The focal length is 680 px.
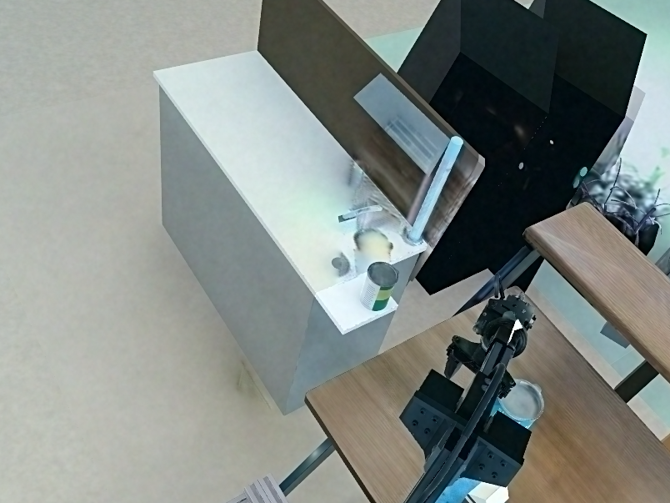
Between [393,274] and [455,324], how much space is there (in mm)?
201

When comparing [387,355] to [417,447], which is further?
[387,355]

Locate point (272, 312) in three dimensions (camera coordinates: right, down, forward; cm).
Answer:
(-14.3, 14.0, 156.4)

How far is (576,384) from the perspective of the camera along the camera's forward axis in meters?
1.075

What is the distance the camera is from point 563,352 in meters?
1.113

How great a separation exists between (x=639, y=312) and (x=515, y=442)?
60.1cm

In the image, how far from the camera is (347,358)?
169.5cm

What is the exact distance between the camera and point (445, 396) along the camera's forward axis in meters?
0.582

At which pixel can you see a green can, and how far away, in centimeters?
(373, 284), 125.8 centimeters

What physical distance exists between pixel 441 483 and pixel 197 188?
1.281 m

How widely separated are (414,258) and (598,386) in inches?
20.51

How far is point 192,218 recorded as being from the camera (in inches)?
71.63

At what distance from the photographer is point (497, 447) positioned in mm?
553

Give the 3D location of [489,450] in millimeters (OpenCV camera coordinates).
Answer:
(127, 163, 552)

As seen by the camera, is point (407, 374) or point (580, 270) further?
point (580, 270)

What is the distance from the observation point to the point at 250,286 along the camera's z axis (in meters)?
1.630

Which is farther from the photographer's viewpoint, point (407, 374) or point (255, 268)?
point (255, 268)

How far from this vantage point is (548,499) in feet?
3.081
